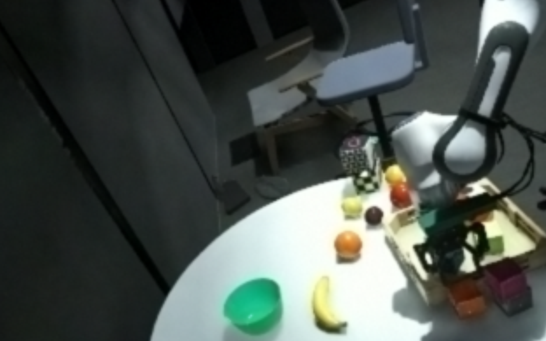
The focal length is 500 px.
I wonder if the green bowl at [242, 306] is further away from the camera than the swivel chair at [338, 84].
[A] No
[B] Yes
A
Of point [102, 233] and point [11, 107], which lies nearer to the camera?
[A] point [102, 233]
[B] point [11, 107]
B
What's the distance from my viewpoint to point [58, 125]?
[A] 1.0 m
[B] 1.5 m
B
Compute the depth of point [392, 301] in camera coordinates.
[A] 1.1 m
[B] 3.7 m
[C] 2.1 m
A
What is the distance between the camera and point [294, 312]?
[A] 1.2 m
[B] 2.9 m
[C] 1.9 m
A
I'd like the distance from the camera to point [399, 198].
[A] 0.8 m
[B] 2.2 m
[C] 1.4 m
C
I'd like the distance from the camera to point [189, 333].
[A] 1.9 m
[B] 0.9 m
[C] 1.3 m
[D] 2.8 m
C
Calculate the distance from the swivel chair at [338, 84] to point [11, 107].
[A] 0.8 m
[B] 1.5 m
B
